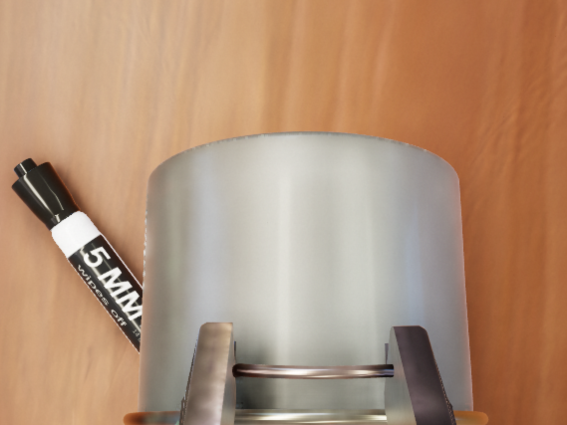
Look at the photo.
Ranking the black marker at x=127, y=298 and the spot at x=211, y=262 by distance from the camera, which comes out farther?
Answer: The black marker at x=127, y=298, I'd say.
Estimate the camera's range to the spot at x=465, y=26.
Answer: About 12.3 inches.
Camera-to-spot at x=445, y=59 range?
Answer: That's 12.4 inches.
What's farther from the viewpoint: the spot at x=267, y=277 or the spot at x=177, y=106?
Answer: The spot at x=177, y=106, I'd say.
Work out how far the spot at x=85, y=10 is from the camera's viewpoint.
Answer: Close to 12.3 inches.
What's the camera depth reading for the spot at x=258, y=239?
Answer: 6.9 inches, roughly.
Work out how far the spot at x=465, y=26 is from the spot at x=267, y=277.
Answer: 7.3 inches
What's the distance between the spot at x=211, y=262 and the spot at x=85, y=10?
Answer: 7.0 inches
